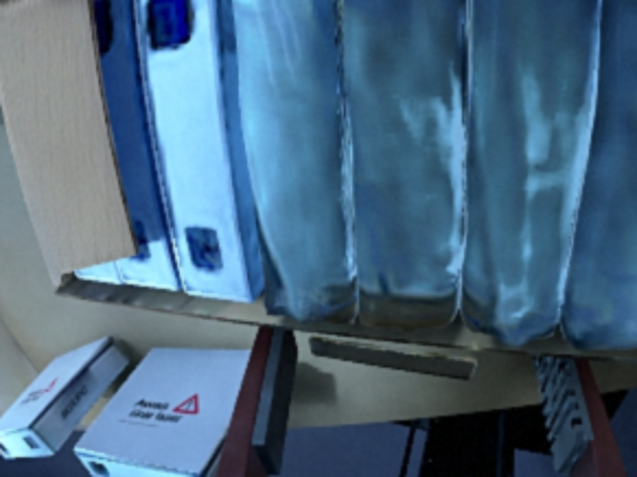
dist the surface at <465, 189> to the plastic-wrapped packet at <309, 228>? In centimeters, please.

about 3.4 cm

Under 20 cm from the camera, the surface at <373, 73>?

yes

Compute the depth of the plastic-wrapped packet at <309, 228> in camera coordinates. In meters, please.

about 0.107 m

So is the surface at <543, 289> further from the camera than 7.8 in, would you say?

no

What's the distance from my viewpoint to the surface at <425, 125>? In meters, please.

about 0.088 m

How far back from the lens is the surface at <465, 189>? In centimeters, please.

about 9.3 cm

